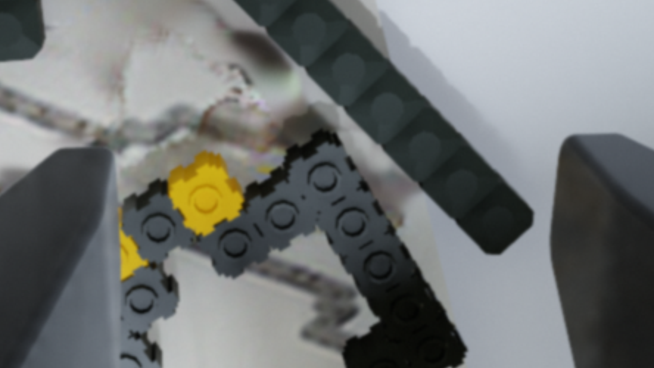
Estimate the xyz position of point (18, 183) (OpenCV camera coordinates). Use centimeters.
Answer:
(-2.0, 0.0, 9.7)

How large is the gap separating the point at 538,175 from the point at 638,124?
0.050ft

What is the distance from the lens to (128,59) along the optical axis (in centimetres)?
19.4

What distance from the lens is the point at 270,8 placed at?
18.6 centimetres

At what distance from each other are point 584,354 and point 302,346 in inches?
4.25

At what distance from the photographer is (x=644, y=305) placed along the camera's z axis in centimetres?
9.2

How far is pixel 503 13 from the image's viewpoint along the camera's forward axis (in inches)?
7.91

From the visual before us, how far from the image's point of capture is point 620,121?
0.681 ft

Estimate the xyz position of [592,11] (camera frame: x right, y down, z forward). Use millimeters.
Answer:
(36, -23, 202)

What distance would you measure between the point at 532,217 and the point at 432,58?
0.083 ft

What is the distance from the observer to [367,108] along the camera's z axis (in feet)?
0.630

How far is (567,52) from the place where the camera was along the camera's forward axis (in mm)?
203

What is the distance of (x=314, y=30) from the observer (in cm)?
18.8

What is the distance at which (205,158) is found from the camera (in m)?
0.195

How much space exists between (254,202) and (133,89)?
0.022 m

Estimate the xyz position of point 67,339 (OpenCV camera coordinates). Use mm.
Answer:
(-14, 9, 82)
